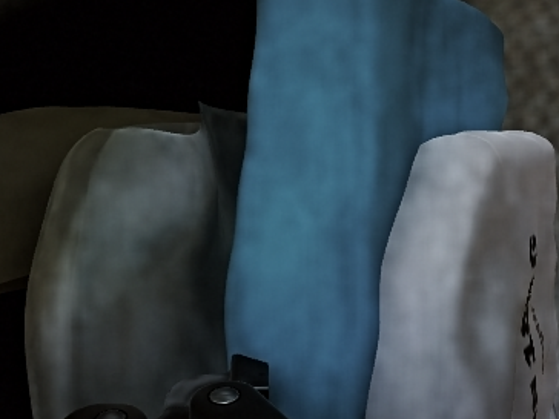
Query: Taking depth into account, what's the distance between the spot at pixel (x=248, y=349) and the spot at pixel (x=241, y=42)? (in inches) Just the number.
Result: 4.4
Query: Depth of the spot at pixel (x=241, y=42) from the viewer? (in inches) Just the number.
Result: 8.5
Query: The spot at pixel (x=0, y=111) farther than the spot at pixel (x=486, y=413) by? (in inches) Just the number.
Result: 1.7
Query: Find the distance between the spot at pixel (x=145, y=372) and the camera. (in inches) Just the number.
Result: 6.0
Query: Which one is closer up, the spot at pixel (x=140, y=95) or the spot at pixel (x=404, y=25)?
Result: spot at pixel (x=404, y=25)
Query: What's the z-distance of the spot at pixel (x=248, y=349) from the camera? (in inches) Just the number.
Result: 5.3
